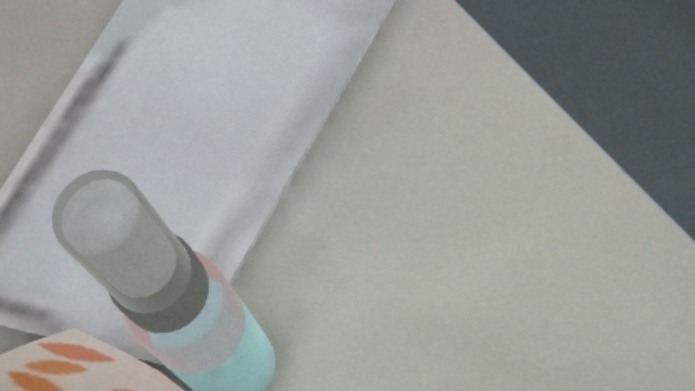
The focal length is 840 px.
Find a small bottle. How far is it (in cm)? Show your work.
Position in the image: (194, 348)
Edges: (163, 363), (239, 296)
Apparent size = √((239 − 163)² + (363 − 296)²) = 101 px
Actual size ≈ 2.7 cm
Depth = focal length × actual size / apparent size = 840 × 2.7 / 101 = 22.5 cm
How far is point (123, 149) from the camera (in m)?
0.31
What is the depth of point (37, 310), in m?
0.30
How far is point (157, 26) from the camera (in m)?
0.33
